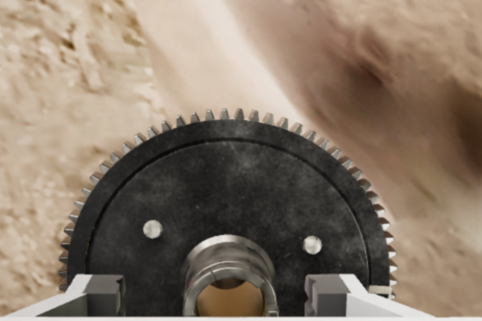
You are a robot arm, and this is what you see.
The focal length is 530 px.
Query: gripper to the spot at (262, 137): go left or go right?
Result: Right
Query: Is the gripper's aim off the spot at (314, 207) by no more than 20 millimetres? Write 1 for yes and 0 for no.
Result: 0
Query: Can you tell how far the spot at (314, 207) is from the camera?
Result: 176 millimetres
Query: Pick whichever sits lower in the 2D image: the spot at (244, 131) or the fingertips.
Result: The fingertips
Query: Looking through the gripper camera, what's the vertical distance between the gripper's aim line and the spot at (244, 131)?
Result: 51 millimetres up
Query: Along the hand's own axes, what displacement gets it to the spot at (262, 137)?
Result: 16 millimetres right, 49 millimetres up and 13 millimetres forward
